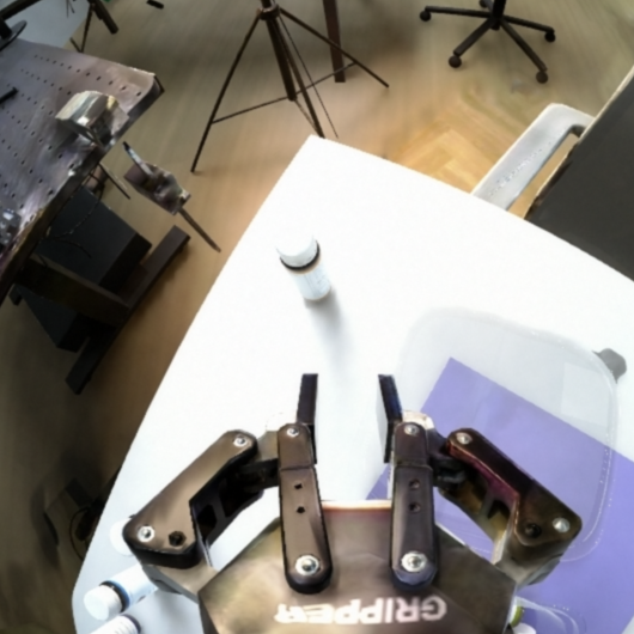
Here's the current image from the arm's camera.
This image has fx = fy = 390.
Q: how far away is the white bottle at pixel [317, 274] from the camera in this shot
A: 9.0 in
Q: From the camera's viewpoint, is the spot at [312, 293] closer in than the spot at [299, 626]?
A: No
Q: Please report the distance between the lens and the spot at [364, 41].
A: 51.7 in
